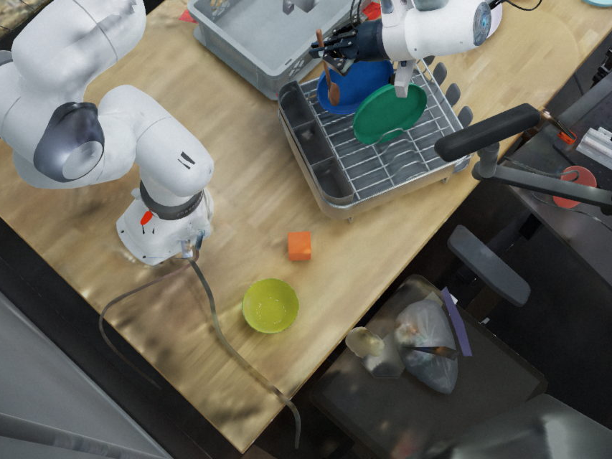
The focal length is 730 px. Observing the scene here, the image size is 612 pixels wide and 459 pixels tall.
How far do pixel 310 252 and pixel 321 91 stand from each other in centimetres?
36.7

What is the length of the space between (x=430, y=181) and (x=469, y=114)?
0.565 ft

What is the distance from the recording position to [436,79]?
1.685 m

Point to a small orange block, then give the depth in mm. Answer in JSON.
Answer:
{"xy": [302, 242], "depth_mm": 1585}

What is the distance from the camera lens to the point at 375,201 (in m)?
1.577

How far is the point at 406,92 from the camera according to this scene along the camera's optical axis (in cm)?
135.6

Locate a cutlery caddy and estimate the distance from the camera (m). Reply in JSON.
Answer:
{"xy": [323, 174], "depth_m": 1.610}

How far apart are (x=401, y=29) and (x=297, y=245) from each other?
21.20 inches

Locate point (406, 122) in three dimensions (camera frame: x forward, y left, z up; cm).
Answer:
(168.5, -23.4, 25.0)

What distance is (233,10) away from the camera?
185.3 centimetres

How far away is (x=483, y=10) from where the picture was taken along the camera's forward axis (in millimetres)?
1190

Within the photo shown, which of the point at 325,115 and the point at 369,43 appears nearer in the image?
the point at 369,43

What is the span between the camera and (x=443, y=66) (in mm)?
1645

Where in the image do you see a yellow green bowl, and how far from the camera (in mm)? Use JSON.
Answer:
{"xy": [262, 306], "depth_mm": 1587}

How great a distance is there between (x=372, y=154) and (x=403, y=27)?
470 mm

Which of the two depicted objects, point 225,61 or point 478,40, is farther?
point 225,61

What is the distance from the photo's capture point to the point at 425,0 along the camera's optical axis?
1208 millimetres

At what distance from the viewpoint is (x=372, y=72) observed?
1638 millimetres

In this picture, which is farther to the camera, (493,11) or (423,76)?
(493,11)

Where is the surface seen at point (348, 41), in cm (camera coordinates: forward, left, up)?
(134.4, -7.9, 34.8)
